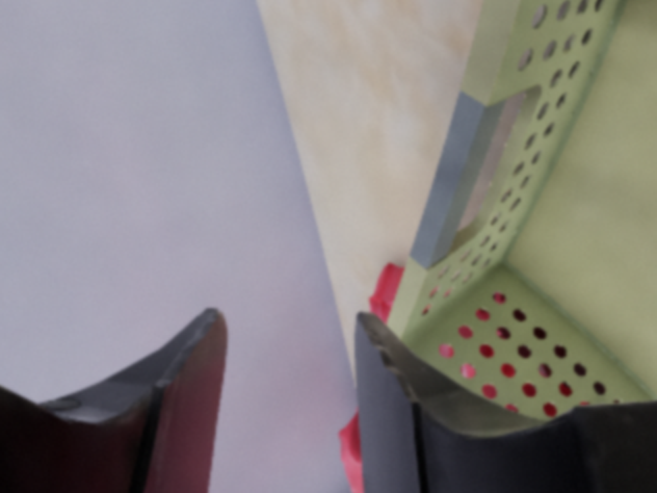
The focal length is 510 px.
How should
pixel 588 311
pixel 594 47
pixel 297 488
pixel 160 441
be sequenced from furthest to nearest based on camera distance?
1. pixel 297 488
2. pixel 588 311
3. pixel 594 47
4. pixel 160 441

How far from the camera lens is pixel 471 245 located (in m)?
0.217

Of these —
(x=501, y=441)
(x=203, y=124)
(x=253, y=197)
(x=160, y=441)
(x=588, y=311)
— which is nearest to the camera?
(x=501, y=441)

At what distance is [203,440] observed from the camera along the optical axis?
0.360ft

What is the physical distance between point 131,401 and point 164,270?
0.985 feet

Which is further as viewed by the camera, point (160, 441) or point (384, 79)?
point (384, 79)

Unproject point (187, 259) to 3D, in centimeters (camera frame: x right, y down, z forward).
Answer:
(-10.5, 0.9, 36.8)

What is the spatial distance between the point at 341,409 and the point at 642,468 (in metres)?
0.557

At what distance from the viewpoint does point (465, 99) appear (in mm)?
143

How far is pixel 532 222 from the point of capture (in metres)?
0.247

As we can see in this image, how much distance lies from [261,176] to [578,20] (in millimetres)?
283

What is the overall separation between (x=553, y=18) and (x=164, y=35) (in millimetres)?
257

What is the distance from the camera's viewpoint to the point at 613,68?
17.5 cm

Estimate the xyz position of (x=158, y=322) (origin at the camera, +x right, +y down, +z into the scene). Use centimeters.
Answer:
(-12.8, 5.7, 36.6)

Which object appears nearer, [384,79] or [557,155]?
[557,155]

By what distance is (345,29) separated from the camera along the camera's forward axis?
282 millimetres

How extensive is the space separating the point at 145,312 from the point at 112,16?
0.212 meters

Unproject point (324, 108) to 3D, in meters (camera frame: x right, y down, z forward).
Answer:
(-0.002, -0.093, 0.336)

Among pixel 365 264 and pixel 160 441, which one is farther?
pixel 365 264

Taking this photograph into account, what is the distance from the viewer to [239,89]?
1.169 ft

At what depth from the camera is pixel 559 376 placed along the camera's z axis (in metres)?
0.234

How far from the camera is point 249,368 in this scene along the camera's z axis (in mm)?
443
